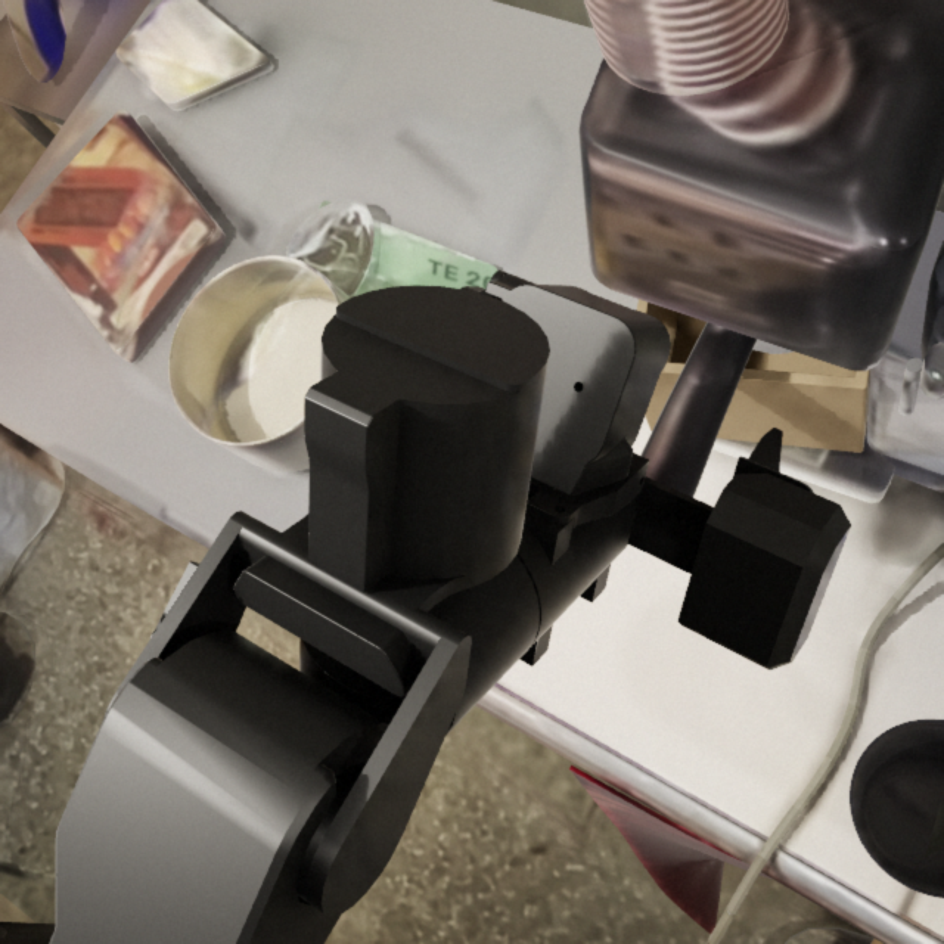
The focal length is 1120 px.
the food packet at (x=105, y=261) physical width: 16.2 centimeters
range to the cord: 64.7 centimeters
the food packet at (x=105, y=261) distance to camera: 112.9 centimeters
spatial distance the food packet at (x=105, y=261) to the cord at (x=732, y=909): 84.8 centimeters
